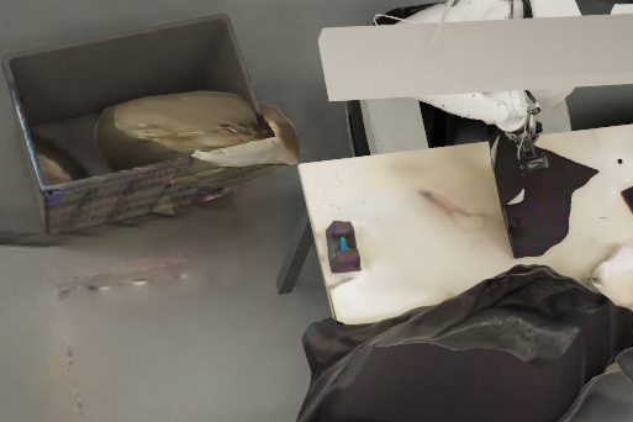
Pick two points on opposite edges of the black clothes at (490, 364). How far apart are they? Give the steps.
True span ≈ 63.7 cm
Endpoints: (382, 419), (614, 303)
Apparent span = √((614 − 382)² + (419 − 303)²) = 259 px
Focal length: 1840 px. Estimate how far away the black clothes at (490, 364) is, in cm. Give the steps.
Depth = focal length × true span ÷ apparent span = 1840 × 63.7 ÷ 259 = 452.5 cm
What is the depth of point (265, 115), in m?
5.11
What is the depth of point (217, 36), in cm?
523.1
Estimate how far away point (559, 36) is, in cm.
330.8
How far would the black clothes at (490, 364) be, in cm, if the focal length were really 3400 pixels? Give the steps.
Depth = focal length × true span ÷ apparent span = 3400 × 63.7 ÷ 259 = 836.2 cm
